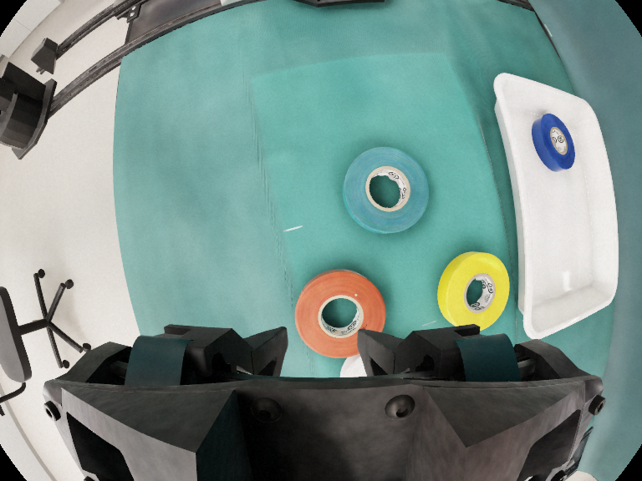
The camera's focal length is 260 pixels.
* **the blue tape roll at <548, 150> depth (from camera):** 218 mm
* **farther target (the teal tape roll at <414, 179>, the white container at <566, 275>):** the white container
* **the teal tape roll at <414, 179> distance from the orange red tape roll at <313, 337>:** 156 mm
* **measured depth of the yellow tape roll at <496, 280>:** 207 mm
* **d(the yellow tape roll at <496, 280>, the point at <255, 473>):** 247 mm
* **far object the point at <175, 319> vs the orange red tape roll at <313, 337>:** the point at <175, 319>
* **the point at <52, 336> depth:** 873 mm
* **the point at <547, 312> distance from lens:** 218 mm
